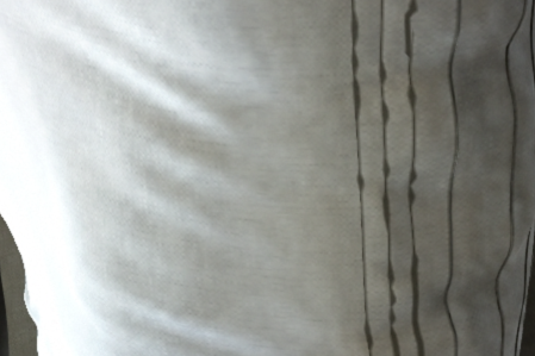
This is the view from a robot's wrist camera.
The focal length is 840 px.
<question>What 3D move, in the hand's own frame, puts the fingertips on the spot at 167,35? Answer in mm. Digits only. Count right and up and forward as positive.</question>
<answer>(-24, +24, +55)</answer>
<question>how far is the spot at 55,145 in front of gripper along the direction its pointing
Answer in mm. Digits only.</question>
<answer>87</answer>
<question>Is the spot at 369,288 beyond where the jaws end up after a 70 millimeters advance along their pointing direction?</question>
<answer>no</answer>
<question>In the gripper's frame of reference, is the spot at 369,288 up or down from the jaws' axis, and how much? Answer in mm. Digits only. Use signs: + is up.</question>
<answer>-22</answer>
